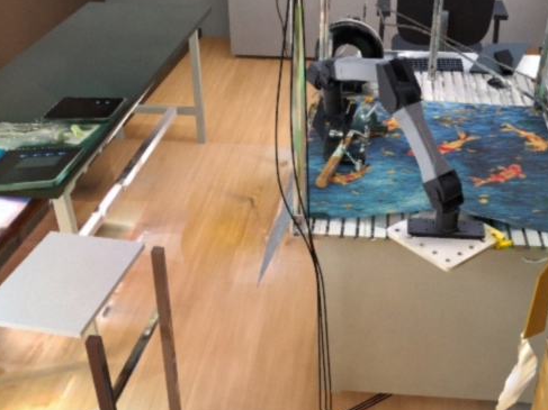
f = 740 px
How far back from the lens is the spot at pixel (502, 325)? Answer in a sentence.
It's roughly 2.11 metres from the lens.
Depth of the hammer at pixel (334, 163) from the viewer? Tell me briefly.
Depth: 2.21 metres.
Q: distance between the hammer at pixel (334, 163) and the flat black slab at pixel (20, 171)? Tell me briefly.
Estimated: 0.93 metres.
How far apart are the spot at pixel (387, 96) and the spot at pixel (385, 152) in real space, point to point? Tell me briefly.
Around 0.49 metres, point to point.
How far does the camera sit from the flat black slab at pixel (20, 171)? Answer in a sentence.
Its depth is about 2.25 metres.
